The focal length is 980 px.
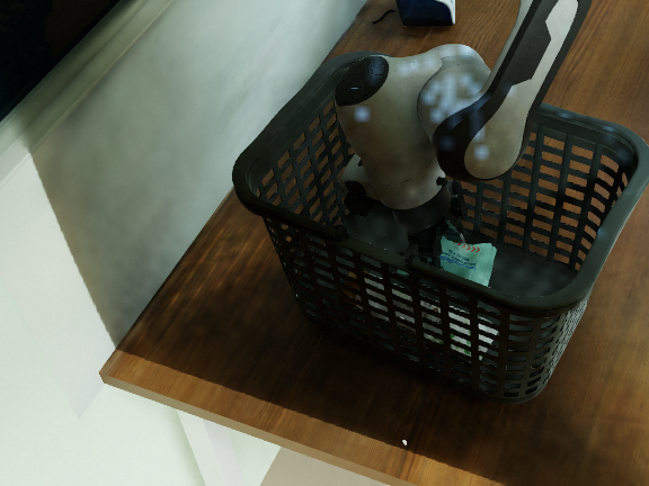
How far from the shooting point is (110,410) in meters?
1.376

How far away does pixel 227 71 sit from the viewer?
1412 mm

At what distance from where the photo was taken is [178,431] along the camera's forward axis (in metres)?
1.590

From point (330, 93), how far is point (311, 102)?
0.140 feet

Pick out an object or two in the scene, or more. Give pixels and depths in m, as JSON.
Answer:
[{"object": "grey plastic basket", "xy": [552, 311], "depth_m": 0.979}]

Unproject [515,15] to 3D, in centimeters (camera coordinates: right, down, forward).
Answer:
(34.2, -40.8, 174.9)

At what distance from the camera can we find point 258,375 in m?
1.289

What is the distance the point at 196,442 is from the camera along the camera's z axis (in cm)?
149.2

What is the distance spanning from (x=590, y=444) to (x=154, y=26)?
0.738 m

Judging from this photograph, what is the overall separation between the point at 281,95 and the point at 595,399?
0.708 meters

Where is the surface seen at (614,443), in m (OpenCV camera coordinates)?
(0.349, 0.242, 1.174)

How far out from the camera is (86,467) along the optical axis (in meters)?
1.357

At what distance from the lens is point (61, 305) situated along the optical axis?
119.7 centimetres

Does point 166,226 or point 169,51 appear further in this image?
point 166,226

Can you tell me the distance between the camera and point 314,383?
1272 millimetres

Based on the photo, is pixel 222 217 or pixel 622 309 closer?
pixel 622 309

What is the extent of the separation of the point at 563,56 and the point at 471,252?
36.2 centimetres

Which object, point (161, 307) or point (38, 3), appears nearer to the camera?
point (38, 3)
